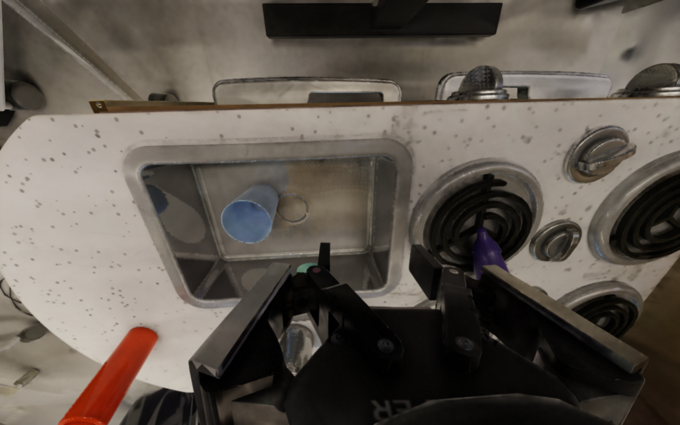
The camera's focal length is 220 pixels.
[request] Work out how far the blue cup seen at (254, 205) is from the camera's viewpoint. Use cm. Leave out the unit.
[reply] 28.3
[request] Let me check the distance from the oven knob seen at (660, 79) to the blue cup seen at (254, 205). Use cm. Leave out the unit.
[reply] 45.7
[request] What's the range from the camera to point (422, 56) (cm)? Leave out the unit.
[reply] 64.3
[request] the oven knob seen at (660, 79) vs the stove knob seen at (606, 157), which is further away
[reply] oven knob
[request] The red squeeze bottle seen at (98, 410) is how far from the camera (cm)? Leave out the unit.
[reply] 20.2
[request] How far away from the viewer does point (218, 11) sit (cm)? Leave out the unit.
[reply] 57.4
